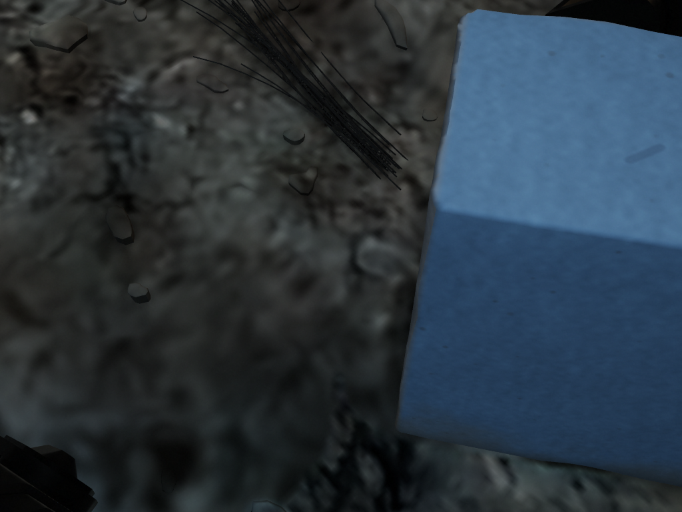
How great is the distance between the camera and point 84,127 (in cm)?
49.2

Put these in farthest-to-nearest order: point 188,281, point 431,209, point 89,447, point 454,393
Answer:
point 188,281 → point 89,447 → point 454,393 → point 431,209

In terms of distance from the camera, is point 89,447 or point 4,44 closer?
point 89,447

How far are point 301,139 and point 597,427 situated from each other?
274mm

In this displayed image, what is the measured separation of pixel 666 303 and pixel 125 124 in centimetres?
38.9

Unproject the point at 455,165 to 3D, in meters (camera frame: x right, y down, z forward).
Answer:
(0.036, -0.028, 0.218)

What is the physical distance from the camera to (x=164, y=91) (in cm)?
51.0

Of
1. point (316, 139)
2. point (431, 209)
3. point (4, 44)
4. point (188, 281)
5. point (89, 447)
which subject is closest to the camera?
point (431, 209)

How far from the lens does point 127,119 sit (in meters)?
0.496

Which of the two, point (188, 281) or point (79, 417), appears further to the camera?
point (188, 281)

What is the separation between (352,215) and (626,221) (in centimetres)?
26.1

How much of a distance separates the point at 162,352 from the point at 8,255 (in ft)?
0.414

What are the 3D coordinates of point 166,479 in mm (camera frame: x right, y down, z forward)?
(-90, 115, 357)

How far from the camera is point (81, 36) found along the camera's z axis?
1.751 ft

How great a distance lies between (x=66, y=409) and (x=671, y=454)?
12.21 inches

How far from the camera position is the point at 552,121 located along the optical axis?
22.8cm

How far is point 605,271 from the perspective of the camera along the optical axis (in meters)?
0.218

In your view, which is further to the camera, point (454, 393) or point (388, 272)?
point (388, 272)

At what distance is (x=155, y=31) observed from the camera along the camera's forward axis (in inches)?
21.30

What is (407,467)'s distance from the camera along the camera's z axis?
1.262ft

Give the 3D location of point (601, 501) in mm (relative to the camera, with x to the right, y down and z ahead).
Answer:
(133, 126, 355)

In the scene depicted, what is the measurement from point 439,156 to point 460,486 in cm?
22.9

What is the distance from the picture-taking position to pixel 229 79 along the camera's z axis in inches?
20.31
